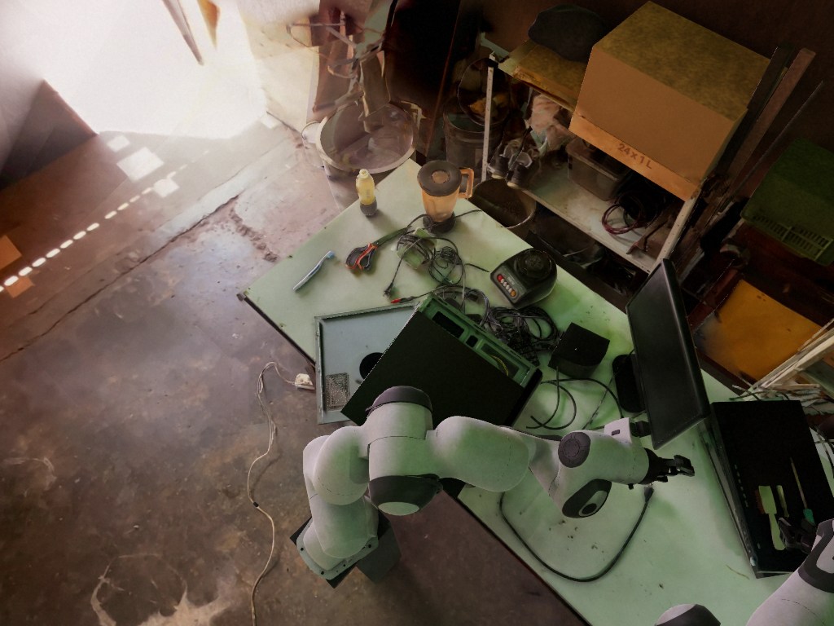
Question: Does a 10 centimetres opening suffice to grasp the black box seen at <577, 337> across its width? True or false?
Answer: false

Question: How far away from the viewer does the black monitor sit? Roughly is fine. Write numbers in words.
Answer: one hundred fifty-one centimetres

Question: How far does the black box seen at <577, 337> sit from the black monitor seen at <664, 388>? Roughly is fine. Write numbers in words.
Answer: twenty-nine centimetres

